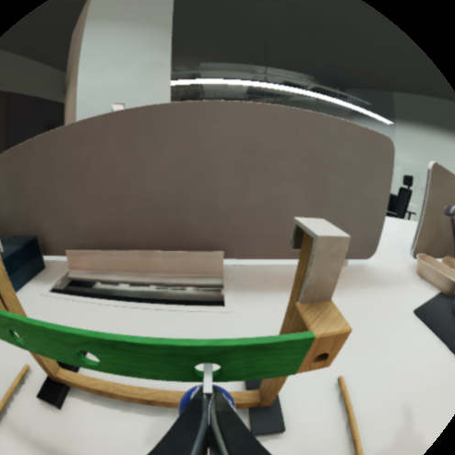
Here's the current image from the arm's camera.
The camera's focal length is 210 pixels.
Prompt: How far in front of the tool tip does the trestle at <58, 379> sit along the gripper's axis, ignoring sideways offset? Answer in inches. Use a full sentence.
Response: Along where the gripper points, the separation between its tips and the trestle at <58, 379> is 3 in.

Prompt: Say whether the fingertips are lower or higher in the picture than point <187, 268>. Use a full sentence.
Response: The fingertips are lower in the picture.

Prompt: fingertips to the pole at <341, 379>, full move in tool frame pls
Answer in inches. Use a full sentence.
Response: Seen from the gripper's frame, the fingertips reach the pole at <341, 379> by moving 6 in to the right, 4 in down and 3 in forward.

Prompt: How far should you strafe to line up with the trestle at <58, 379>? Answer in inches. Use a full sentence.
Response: To be in line with the trestle at <58, 379>, the fingertips should slide 7 in to the left.

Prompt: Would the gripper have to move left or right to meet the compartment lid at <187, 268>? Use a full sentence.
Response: With respect to the fingers, the compartment lid at <187, 268> is located on the left.

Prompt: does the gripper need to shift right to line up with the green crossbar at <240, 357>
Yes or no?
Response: Yes

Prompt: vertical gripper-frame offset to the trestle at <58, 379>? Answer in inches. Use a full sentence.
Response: Relative to where the jaws point in the wrist view, the trestle at <58, 379> is 4 in down.

